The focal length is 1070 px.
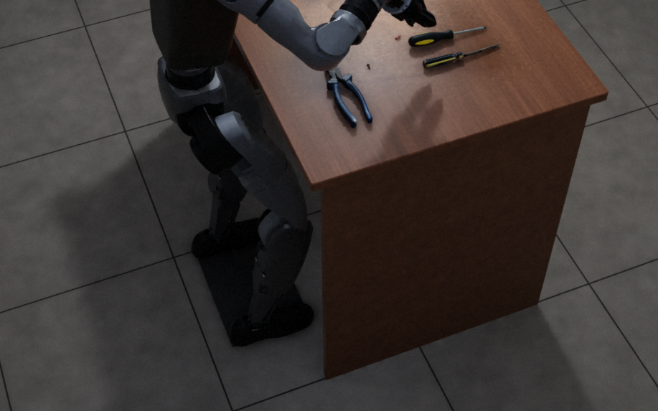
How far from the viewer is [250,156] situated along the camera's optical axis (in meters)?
2.059

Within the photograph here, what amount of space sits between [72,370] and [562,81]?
1290mm

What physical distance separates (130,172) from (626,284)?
1309 millimetres

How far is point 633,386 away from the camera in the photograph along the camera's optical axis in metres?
2.450

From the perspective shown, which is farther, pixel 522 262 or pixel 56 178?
pixel 56 178

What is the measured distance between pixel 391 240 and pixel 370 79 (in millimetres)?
329

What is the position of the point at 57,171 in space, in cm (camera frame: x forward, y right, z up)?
(286.3, -72.4, 9.2)

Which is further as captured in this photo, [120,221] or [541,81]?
[120,221]

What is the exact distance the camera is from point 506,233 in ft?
7.497

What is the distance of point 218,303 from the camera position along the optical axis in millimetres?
2591

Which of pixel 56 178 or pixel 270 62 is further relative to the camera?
pixel 56 178

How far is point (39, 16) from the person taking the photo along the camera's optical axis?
324.7cm

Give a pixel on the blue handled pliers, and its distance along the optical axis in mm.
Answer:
(331, 82), 1994 mm

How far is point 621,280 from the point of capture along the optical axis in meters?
2.631

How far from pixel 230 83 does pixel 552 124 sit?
2.185 feet

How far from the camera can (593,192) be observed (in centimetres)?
280.6

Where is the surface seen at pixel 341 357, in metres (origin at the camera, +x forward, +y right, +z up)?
(2.412, 0.029, -0.342)

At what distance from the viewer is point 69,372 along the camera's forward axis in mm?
2482
